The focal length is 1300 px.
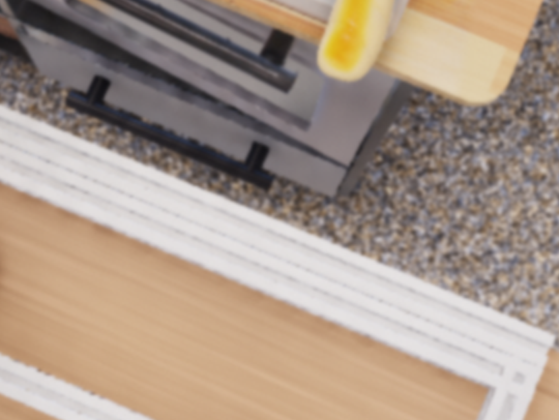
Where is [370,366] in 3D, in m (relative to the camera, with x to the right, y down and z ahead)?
(0.052, 0.089, 0.744)

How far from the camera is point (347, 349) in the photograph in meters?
0.745

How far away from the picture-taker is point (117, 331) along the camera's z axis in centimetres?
74.1

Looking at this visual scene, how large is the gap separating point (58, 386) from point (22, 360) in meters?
0.035

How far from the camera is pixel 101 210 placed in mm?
730

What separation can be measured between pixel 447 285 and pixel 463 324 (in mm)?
560

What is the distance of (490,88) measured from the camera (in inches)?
30.29

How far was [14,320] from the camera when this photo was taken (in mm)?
739

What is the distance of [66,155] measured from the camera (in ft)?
2.409

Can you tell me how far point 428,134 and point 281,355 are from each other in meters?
0.604

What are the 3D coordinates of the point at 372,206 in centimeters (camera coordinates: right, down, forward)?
(9.1, -0.4, 129.4)

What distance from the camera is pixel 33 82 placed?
1.297 metres

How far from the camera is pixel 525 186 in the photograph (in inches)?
51.32

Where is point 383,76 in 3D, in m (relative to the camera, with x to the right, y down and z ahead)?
(0.064, -0.082, 0.812)

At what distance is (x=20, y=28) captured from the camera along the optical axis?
1120 mm

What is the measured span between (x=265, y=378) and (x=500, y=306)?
58.8 centimetres
